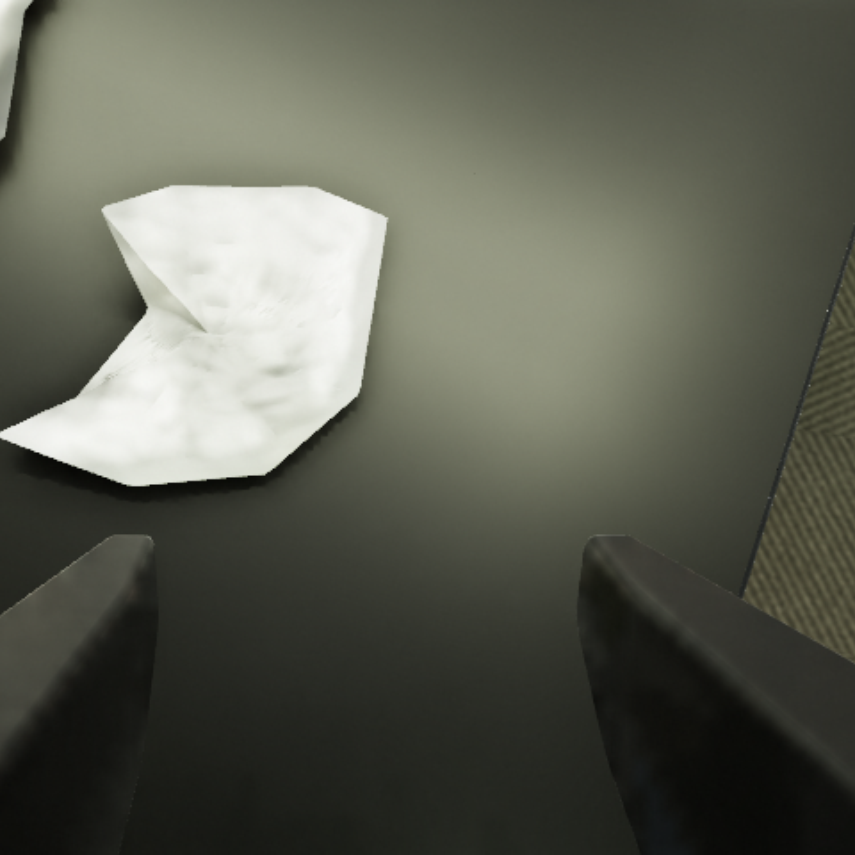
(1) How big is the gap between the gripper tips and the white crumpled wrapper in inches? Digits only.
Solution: 5.0
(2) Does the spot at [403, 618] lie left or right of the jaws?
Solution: right
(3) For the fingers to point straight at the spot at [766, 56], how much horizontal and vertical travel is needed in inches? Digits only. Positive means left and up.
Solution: (-4.0, +1.4)
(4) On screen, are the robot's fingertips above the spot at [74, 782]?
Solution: yes
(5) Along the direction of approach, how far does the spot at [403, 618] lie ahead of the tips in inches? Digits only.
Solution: 3.9
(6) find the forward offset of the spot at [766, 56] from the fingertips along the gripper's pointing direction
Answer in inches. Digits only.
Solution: 6.7
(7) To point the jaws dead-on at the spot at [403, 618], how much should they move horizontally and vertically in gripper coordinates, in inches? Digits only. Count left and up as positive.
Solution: (-0.6, -2.8)
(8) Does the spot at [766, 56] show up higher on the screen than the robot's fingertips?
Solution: yes
